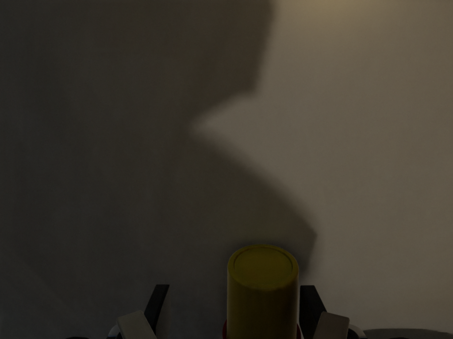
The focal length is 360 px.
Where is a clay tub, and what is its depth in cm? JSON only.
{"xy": [252, 298], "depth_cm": 17.1}
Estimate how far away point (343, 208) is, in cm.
19.0
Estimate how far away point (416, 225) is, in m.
0.20
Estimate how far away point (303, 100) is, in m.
0.16
